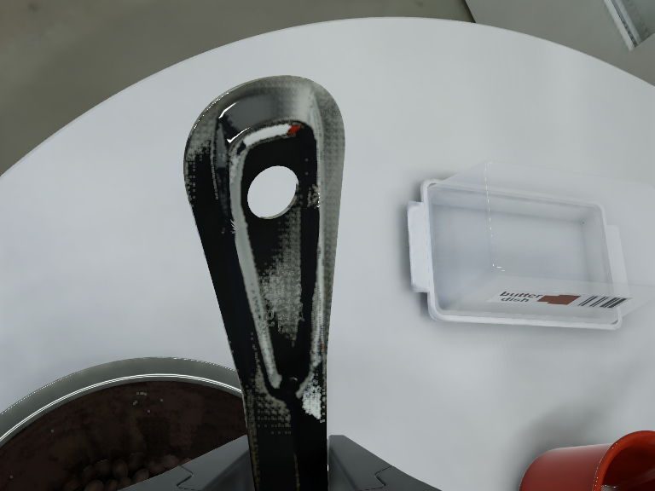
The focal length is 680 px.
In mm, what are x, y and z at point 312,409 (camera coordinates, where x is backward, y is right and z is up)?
(-145, -3, -35)

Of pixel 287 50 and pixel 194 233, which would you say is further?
pixel 287 50

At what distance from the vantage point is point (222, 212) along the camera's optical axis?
0.364 feet

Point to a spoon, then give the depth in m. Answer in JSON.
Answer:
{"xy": [289, 266], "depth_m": 0.124}

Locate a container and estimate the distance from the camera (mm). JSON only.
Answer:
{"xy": [594, 268], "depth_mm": 416}

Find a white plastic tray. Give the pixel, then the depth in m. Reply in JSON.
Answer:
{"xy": [422, 282], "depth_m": 0.441}

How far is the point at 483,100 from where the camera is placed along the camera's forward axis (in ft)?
1.751

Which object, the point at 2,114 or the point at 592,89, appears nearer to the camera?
the point at 592,89

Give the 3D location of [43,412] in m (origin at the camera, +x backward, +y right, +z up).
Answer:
(-0.289, -0.121, -0.071)

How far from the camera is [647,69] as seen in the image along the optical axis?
1225 millimetres

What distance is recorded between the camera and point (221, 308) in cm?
12.0

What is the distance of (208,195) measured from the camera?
0.108 metres

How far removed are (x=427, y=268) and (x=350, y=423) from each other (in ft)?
0.365

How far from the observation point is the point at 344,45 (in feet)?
1.652

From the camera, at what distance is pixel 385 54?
514mm

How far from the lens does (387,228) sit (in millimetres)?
467

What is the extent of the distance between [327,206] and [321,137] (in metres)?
0.014

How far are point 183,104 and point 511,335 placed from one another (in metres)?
0.273

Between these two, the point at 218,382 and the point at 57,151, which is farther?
the point at 57,151

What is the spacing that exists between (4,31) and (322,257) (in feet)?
4.118
